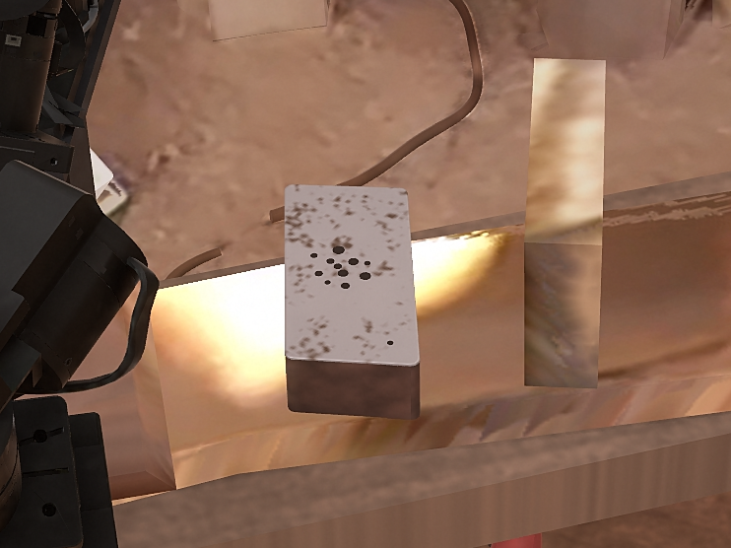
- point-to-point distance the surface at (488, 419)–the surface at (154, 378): 6.2in
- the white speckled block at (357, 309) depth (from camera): 45.1in
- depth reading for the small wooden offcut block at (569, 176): 44.0in
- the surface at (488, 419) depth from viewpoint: 45.3in
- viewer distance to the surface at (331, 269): 45.9in
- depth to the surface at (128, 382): 44.6in
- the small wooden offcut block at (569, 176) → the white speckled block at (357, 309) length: 4.6in
